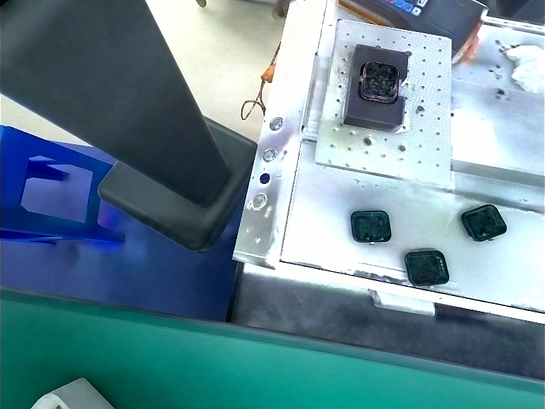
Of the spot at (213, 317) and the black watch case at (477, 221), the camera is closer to the black watch case at (477, 221).
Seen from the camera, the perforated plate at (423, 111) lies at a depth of 0.234 m.
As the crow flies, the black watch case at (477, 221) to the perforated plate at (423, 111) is 0.153 m.
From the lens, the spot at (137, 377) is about 0.180 m away.
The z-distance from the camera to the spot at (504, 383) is 0.184 m.
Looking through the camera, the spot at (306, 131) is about 0.242 m away.
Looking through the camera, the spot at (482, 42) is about 0.309 m away.
